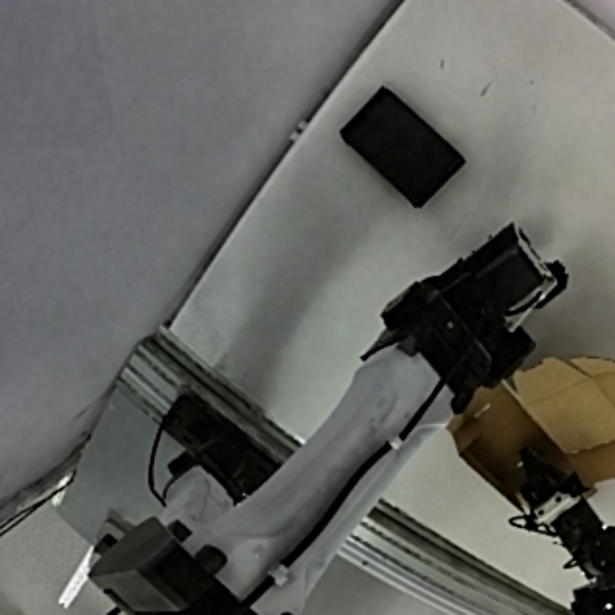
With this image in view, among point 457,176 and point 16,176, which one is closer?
point 16,176

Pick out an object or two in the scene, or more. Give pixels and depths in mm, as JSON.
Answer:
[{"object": "black rectangular box", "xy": [417, 172], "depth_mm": 476}]

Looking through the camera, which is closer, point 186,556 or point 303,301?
point 186,556

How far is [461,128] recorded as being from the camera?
48.0cm

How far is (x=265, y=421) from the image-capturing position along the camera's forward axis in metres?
0.63

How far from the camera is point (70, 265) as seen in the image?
319 millimetres

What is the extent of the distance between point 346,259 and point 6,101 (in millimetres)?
426

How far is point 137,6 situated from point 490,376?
1.393ft

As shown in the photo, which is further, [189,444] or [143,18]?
[189,444]

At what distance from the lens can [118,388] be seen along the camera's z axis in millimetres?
639

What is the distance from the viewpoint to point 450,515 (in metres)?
0.58

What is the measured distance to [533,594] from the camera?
1.948ft

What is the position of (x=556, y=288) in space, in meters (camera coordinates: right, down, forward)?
(0.255, -0.016, 0.405)

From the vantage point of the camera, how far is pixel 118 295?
1.440ft

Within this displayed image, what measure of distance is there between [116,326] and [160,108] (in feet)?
0.96

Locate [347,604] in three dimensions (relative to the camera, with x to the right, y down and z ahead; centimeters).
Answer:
(6.5, 50.3, 63.0)

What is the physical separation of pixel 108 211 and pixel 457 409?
29.3cm

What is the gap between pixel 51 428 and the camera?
520mm
